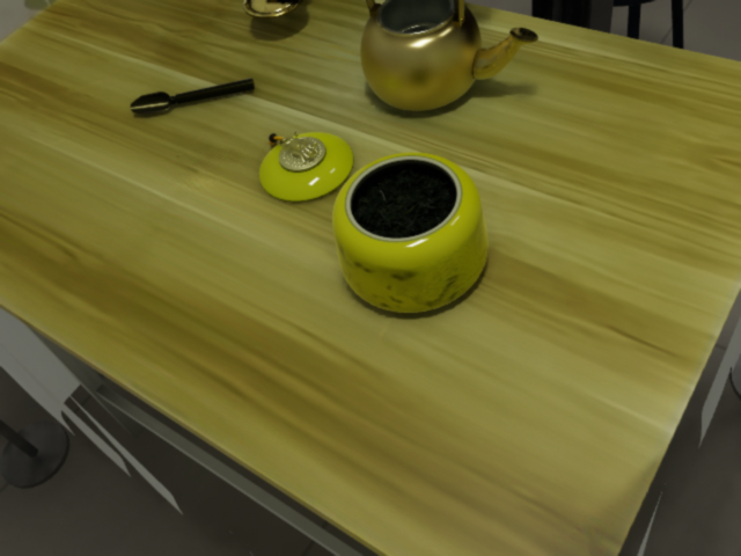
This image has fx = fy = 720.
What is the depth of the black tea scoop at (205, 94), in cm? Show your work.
Physical size: about 14.8 cm
Edge pixels: (130, 106), (254, 87)
Size in the image = sqrt((254 - 130)^2 + (106 - 87)^2) = 125 px
Depth = focal length * physical size / size in the image = 720 * 14.8 / 125 = 85.2 cm
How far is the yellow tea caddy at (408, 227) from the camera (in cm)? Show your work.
Physical size: about 13.7 cm
Edge pixels: (394, 154), (426, 311)
Size in the image = sqrt((426 - 394)^2 + (311 - 154)^2) = 160 px
Depth = focal length * physical size / size in the image = 720 * 13.7 / 160 = 61.6 cm
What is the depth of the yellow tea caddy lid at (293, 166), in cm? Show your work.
Physical size: about 9.7 cm
Edge pixels: (260, 166), (353, 166)
Size in the image = 353 - 260 = 93 px
Depth = focal length * physical size / size in the image = 720 * 9.7 / 93 = 75.1 cm
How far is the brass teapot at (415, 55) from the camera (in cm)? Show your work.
Physical size: about 15.8 cm
Edge pixels: (360, 55), (515, 55)
Size in the image = 515 - 360 = 155 px
Depth = focal length * physical size / size in the image = 720 * 15.8 / 155 = 73.4 cm
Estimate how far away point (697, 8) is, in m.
1.97
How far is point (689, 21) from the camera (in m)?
1.95
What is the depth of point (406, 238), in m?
0.56
